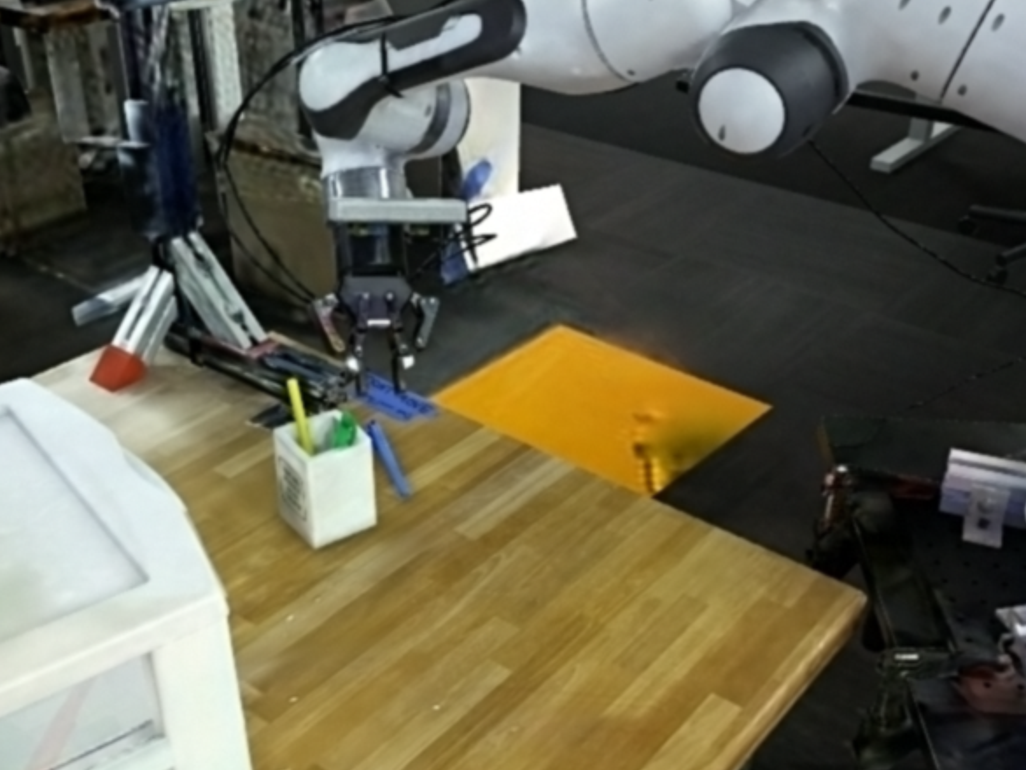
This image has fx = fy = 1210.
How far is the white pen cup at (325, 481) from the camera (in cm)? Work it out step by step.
Physical size ~ 12.0 cm
Edge pixels: (320, 413), (330, 542)
Apparent size = sqrt((330 - 320)**2 + (542 - 413)**2) = 129 px
Depth = focal length * physical size / apparent size = 1210 * 12.0 / 129 = 112.6 cm
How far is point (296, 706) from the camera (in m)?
0.941
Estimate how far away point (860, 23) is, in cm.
88.7
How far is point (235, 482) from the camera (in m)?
1.204
